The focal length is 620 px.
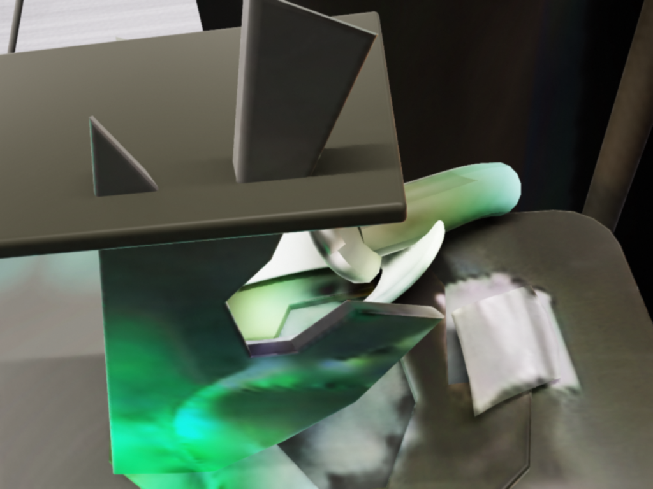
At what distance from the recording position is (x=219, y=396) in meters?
0.155

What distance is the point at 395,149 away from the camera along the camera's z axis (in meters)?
0.094

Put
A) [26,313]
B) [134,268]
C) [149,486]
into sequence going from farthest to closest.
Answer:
1. [26,313]
2. [149,486]
3. [134,268]

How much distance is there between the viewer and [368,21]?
119mm

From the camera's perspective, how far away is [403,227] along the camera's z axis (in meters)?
0.226

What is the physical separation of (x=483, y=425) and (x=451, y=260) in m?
0.075

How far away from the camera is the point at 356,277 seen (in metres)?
0.218

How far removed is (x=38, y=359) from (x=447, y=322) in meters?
0.163

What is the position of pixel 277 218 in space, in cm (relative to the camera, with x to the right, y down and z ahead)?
(-0.7, -0.4, 8.8)

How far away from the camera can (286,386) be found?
0.152 meters

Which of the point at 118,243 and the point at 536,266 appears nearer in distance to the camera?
the point at 118,243

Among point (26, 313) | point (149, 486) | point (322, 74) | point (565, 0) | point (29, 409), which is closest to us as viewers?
point (322, 74)

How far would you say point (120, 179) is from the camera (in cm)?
9.1

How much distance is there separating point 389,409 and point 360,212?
0.476 ft

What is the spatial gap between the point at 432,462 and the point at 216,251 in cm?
12.6

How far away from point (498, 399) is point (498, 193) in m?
0.086

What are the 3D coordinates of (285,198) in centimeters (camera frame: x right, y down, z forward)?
(-0.6, -0.7, 8.9)

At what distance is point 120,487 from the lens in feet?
0.686

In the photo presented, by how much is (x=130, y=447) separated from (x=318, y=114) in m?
0.140

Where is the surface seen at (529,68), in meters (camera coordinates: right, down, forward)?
(0.226, -0.196, 0.688)

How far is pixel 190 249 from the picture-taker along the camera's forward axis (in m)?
0.106

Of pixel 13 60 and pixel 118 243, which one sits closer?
pixel 118 243

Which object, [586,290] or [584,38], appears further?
[584,38]
